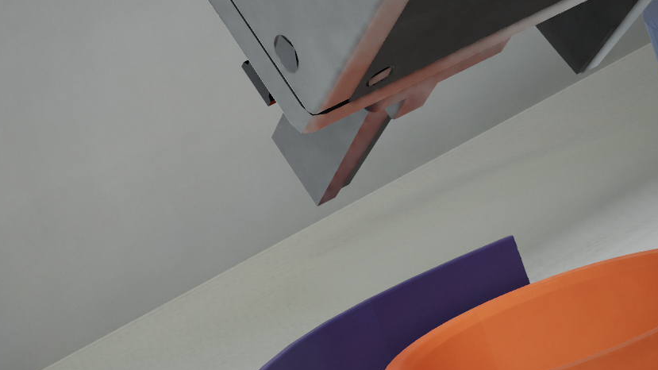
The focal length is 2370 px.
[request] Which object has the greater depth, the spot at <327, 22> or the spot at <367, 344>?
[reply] the spot at <367, 344>
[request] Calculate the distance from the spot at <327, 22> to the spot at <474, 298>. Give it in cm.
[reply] 19.6 cm
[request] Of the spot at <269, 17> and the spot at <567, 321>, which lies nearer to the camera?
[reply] the spot at <269, 17>
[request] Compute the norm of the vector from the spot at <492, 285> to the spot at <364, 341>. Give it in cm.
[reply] 3.1 cm
